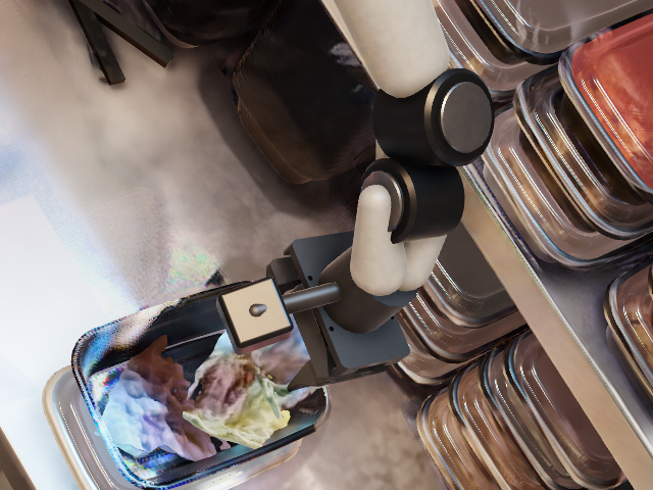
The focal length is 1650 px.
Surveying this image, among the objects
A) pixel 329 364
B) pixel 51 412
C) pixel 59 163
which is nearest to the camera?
pixel 329 364

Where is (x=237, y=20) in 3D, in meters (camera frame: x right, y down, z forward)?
(-0.082, -0.205, 1.506)

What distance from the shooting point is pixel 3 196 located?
1.39 m

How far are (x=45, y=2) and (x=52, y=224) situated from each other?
0.754ft

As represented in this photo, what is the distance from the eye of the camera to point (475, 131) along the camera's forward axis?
1.07 m

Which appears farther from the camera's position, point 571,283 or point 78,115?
point 78,115

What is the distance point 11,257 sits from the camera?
4.488ft

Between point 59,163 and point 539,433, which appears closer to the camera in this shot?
point 539,433

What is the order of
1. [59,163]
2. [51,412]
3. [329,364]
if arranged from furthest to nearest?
[59,163], [51,412], [329,364]

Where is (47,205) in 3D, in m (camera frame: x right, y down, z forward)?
(-0.238, -0.033, 1.405)

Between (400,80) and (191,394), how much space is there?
374mm

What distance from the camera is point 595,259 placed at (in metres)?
1.18

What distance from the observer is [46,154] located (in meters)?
1.43

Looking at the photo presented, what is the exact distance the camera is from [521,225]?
1.21 m

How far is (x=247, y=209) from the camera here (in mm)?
1490

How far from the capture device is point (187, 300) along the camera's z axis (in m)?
1.31

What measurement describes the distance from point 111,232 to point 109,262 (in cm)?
3.0

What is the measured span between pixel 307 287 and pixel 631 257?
0.875 feet

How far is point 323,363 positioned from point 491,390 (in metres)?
0.21

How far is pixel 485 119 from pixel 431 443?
0.41m

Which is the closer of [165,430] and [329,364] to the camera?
[329,364]

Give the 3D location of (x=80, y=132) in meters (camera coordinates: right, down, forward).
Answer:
(-0.217, -0.099, 1.454)

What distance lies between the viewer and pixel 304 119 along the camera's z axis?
1.46 m
